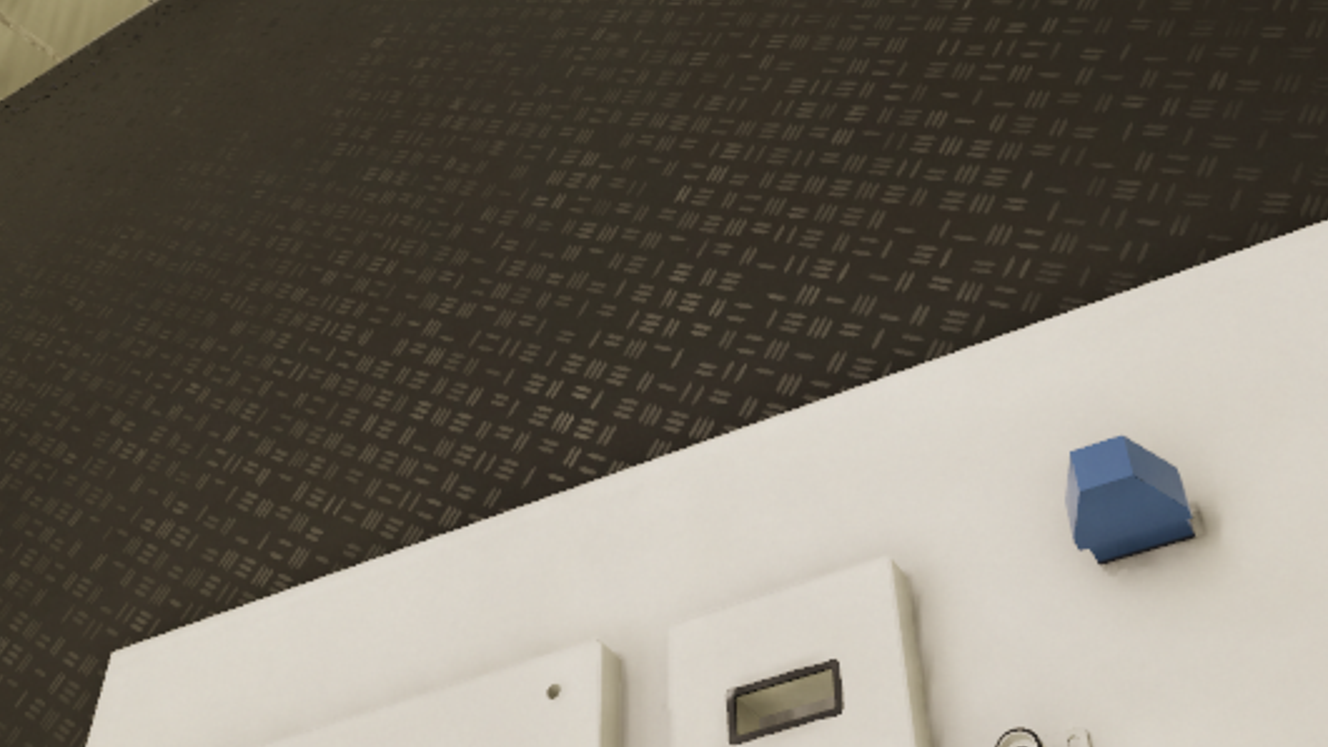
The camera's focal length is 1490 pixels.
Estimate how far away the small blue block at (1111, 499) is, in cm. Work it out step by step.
Actual size ≈ 2.1 cm
Opposite edges: (1067, 512), (1182, 479)
Size in pixels = √((1182 − 1067)² + (512 − 479)²) = 120 px
Depth = focal length × actual size / size in pixels = 1490 × 2.1 / 120 = 26.1 cm
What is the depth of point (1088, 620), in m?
0.27
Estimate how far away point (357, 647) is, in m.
0.35
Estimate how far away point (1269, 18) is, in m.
0.35
